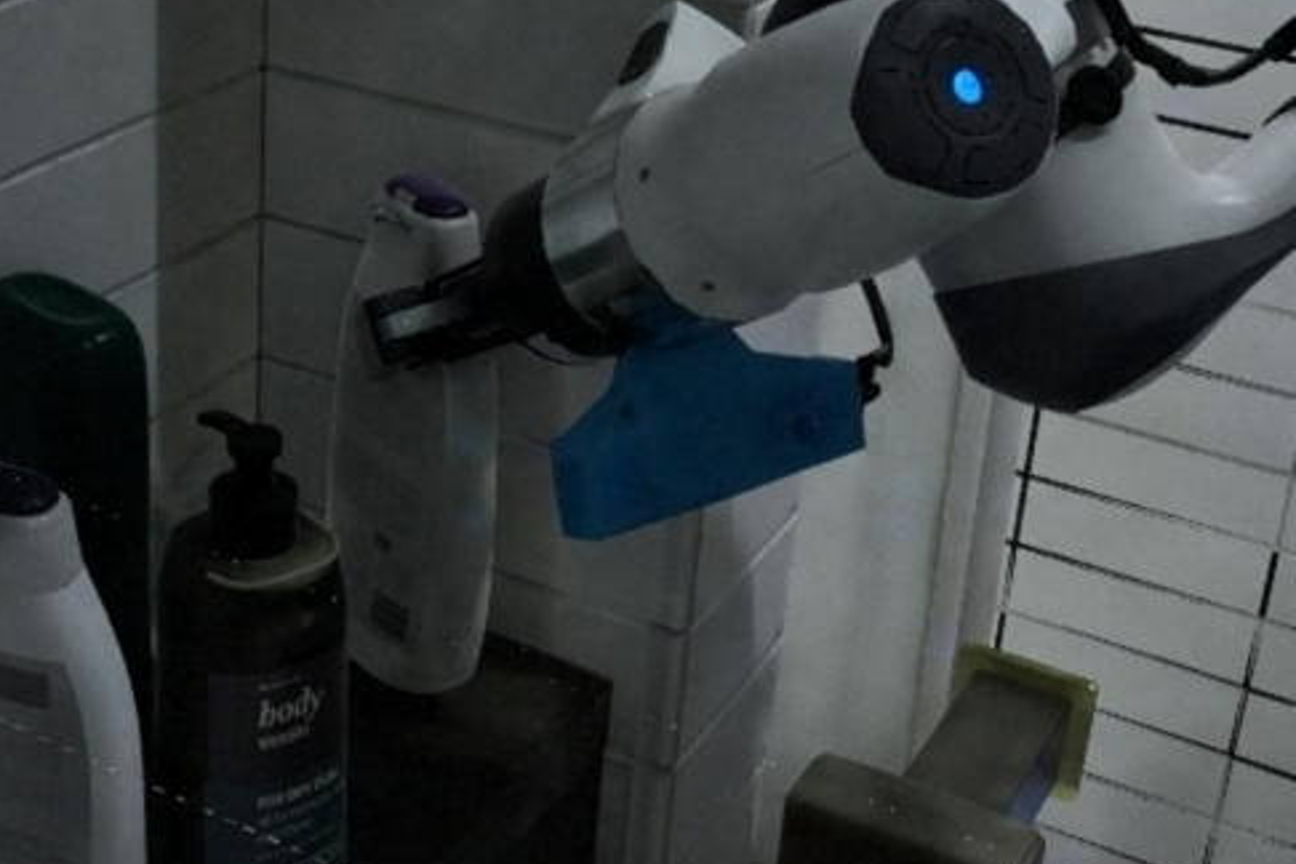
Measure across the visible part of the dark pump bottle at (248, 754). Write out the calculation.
Actual size: about 7.0 cm
Opposite edges: (154, 754), (346, 754)
Size in the image = 346 - 154 = 192 px
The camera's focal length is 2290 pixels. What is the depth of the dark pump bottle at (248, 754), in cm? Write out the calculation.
Distance = focal length * actual size / size in the image = 2290 * 7.0 / 192 = 83.5 cm
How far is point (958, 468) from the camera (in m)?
1.351
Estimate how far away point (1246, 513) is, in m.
2.045
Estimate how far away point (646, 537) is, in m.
1.032
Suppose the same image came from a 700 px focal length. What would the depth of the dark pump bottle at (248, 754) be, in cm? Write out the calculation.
Distance = focal length * actual size / size in the image = 700 * 7.0 / 192 = 25.5 cm
